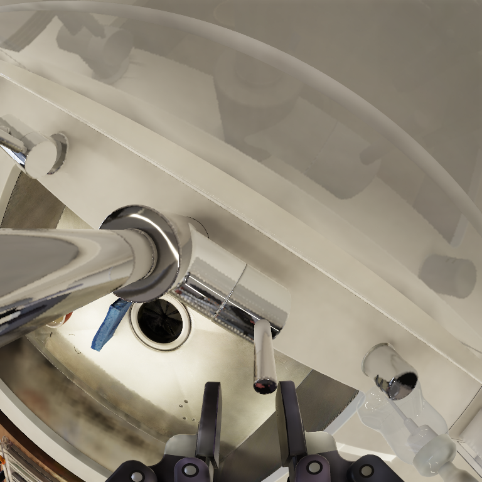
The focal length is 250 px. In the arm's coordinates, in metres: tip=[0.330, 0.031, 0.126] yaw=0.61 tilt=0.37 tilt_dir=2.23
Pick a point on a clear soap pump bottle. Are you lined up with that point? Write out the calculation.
Clear soap pump bottle: pixel (395, 425)
Spot straight below the gripper: (248, 343)
Error right in the picture ≈ 0.146 m
Error up in the picture ≈ -0.112 m
Picture right, in the arm's axes = (cos(yaw), sin(yaw)) = (cos(0.61), sin(0.61)) = (0.820, 0.573)
Picture up, in the arm's axes = (-sin(yaw), cos(yaw)) = (-0.573, 0.820)
Move = error right × picture right + error up × picture up = 0.146 × (0.820, 0.573) + (-0.112) × (-0.573, 0.820) = (0.184, -0.008) m
Goal = tip + move = (0.330, 0.031) + (0.184, -0.008) = (0.514, 0.023) m
Distance to move = √(0.184² + (-0.008)²) = 0.184 m
Lined up (within 0.02 m)? 0.184 ≥ 0.02, so no
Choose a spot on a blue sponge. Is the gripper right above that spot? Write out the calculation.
Blue sponge: pixel (103, 331)
Spot straight below the gripper: (248, 343)
Error right in the picture ≈ -0.235 m
Error up in the picture ≈ -0.083 m (measured in the arm's xy plane; from this camera angle, the point appears above the landing spot)
Picture right, in the arm's axes = (cos(yaw), sin(yaw)) = (cos(0.61), sin(0.61)) = (0.820, 0.573)
Picture up, in the arm's axes = (-sin(yaw), cos(yaw)) = (-0.573, 0.820)
Move = error right × picture right + error up × picture up = -0.235 × (0.820, 0.573) + (-0.083) × (-0.573, 0.820) = (-0.145, -0.203) m
Goal = tip + move = (0.330, 0.031) + (-0.145, -0.203) = (0.185, -0.172) m
Distance to move = √((-0.145)² + (-0.203)²) = 0.249 m
Lined up (within 0.02 m)? 0.249 ≥ 0.02, so no
